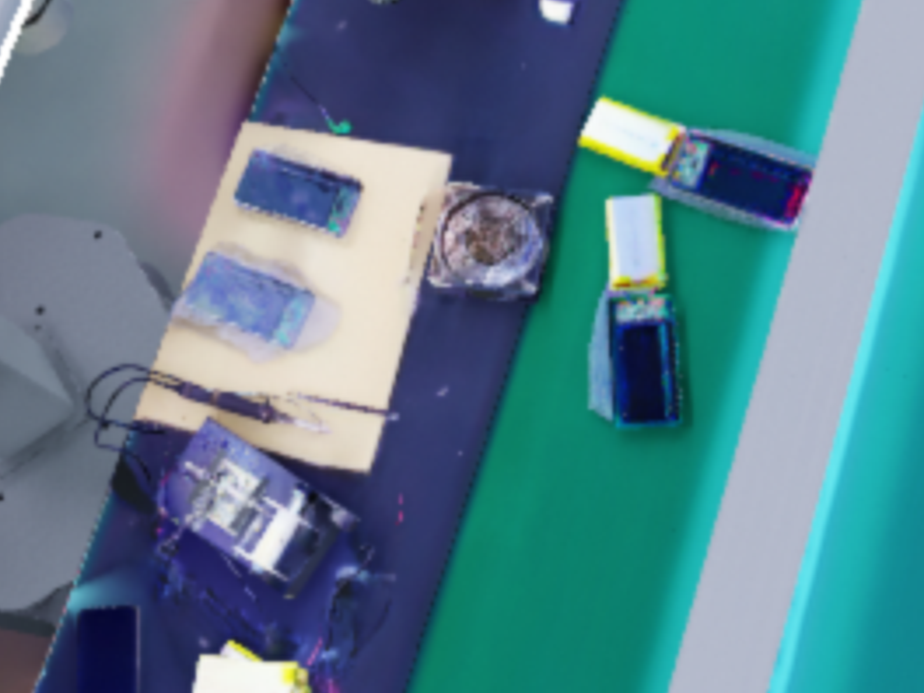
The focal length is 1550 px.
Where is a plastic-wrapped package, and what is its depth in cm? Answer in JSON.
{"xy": [274, 309], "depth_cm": 186.4}
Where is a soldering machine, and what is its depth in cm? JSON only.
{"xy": [211, 498], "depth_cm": 176.2}
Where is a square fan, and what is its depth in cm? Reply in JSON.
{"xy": [505, 239], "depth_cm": 181.1}
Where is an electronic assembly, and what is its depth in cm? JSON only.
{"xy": [652, 386], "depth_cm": 174.7}
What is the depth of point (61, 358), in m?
2.310
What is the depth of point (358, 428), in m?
1.814
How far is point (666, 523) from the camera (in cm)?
170.4
